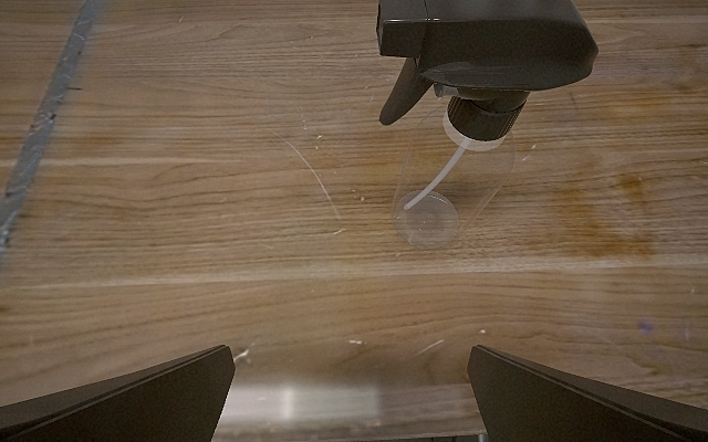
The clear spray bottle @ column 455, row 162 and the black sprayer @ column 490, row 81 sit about 4.9 centimeters from each other.
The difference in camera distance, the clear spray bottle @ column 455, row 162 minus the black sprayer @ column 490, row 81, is 4.3 centimeters.
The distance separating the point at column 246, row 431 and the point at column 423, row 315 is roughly 14.0 centimeters.
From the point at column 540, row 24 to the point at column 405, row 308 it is 19.3 centimeters.
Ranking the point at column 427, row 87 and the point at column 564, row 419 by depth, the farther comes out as the point at column 427, row 87.
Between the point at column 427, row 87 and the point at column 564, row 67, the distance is 5.4 centimeters.
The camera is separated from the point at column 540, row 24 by 12.4 centimeters.
